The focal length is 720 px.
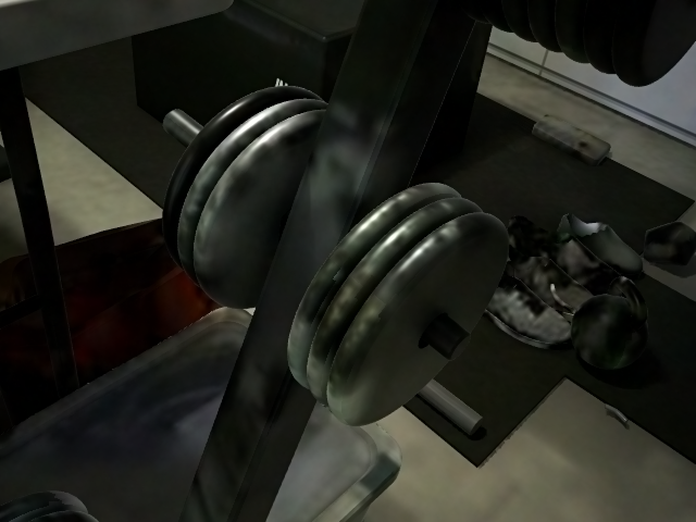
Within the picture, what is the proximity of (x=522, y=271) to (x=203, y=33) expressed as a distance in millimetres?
959

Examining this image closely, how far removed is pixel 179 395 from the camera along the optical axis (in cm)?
106.3

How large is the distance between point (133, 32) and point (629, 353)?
3.829 feet

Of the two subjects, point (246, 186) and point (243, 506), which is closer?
point (246, 186)

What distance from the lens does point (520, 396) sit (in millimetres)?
1471

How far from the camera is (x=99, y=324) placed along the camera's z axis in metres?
1.09

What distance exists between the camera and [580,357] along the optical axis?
5.170 feet

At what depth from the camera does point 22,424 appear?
0.98 metres

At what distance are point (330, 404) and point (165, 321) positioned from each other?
85.9 centimetres

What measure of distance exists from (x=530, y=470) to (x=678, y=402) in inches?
15.57

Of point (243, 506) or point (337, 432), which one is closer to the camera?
point (243, 506)

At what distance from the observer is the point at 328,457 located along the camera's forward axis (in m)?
1.01

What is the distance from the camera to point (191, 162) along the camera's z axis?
1.506ft

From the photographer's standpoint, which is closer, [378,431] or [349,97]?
[349,97]

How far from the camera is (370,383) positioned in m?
0.43

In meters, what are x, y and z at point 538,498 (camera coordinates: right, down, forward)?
(0.345, 0.430, 1.305)

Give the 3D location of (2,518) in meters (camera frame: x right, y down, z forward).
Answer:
(-0.317, 0.236, 0.663)
